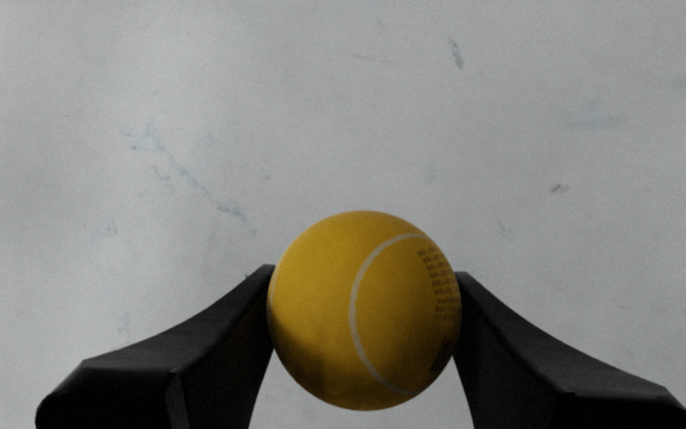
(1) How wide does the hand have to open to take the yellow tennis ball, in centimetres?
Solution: 5.2 centimeters
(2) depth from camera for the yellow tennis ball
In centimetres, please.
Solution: 8.7 centimeters
